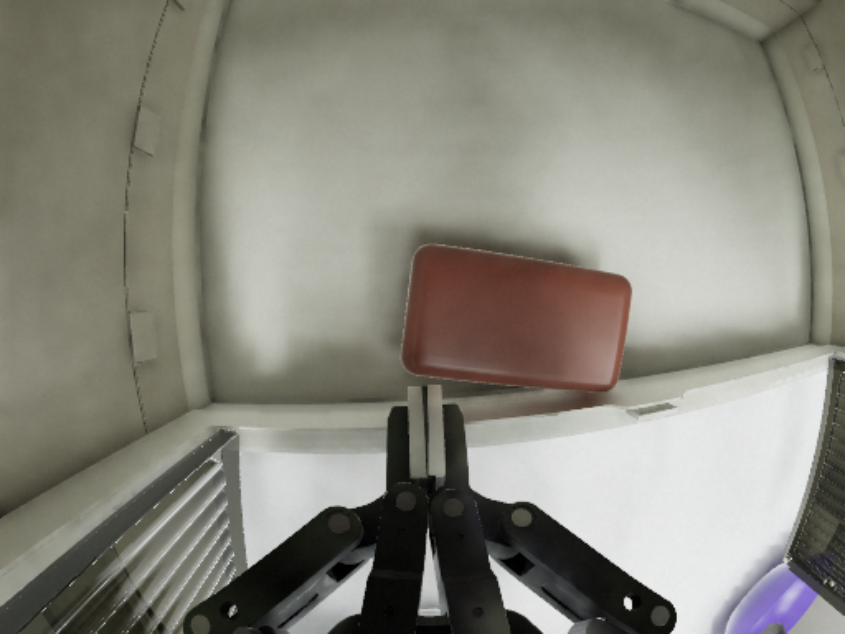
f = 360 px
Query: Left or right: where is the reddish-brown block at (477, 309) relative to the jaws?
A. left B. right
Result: B
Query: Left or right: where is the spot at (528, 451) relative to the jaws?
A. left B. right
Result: B
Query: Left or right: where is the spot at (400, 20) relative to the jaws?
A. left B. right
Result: A
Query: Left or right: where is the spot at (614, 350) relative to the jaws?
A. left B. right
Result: B
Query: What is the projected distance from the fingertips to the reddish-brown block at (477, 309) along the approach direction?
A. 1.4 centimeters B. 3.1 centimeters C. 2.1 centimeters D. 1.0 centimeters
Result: B
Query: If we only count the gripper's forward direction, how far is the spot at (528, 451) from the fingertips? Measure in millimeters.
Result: 21 millimeters
